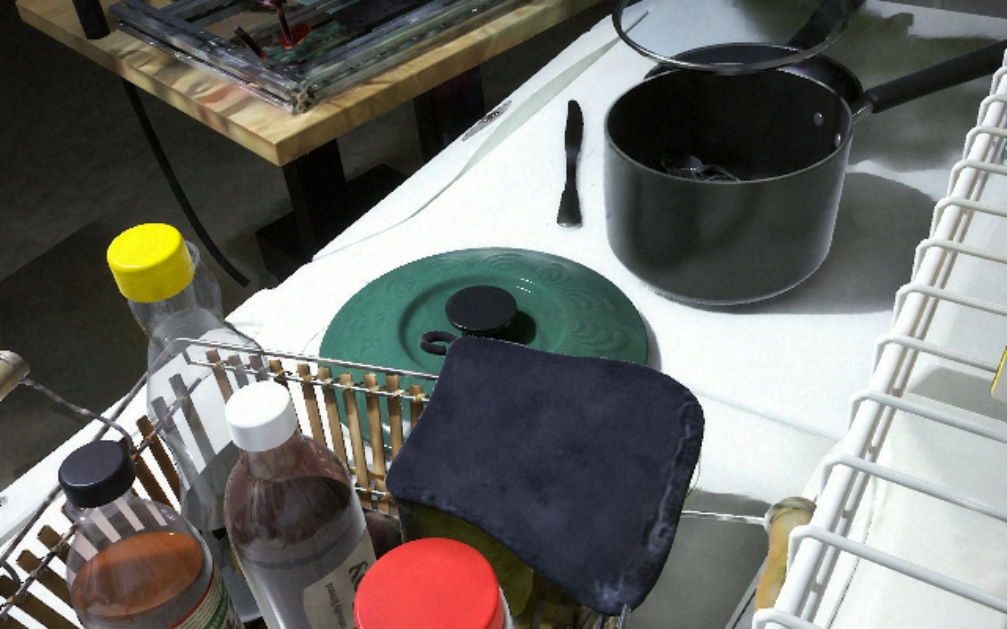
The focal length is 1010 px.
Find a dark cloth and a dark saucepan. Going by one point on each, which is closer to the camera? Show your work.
Dark cloth: pixel (520, 422), depth ≈ 54.8 cm
Dark saucepan: pixel (814, 121), depth ≈ 81.2 cm
Depths: 54.8 < 81.2
Answer: dark cloth
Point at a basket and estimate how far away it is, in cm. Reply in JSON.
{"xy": [372, 408], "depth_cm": 61.9}
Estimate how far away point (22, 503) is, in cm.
72.8
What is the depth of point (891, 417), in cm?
28.9
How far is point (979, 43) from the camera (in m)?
1.061
